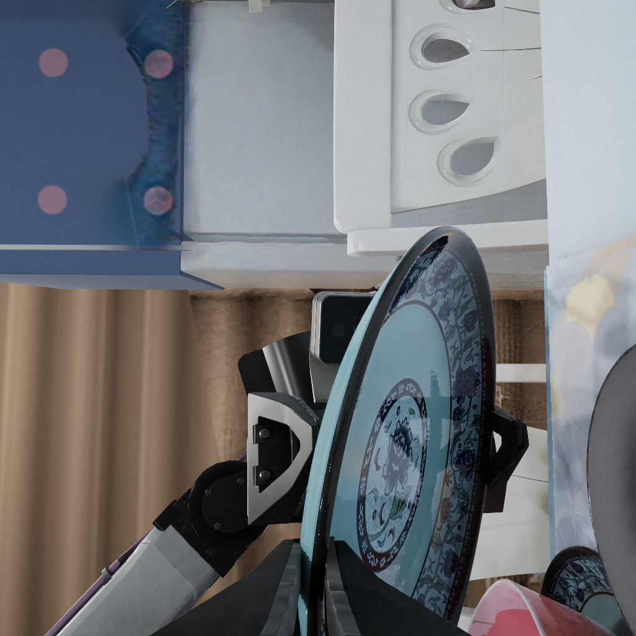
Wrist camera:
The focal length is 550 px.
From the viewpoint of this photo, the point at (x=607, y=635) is 298 millimetres away.
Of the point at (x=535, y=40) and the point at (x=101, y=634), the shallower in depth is the point at (x=101, y=634).
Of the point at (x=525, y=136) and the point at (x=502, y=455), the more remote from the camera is the point at (x=525, y=136).
